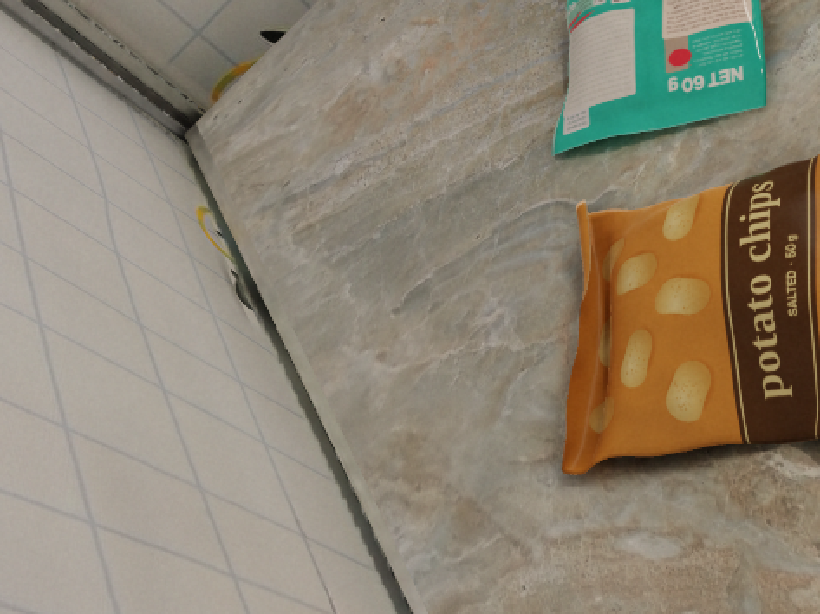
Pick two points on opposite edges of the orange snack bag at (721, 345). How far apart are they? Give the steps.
True span ≈ 13.0 cm
Edges: (703, 190), (733, 443)
Span in the image = √((733 − 703)² + (443 − 190)²) = 255 px
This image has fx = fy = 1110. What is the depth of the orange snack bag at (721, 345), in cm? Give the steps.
Distance from the camera = focal length × true span / span in the image = 1110 × 13.0 / 255 = 56.6 cm
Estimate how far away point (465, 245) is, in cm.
70.6
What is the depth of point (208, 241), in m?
0.859
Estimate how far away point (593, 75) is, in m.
0.679
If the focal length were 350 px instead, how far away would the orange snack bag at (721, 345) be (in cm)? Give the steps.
Distance from the camera = focal length × true span / span in the image = 350 × 13.0 / 255 = 17.8 cm
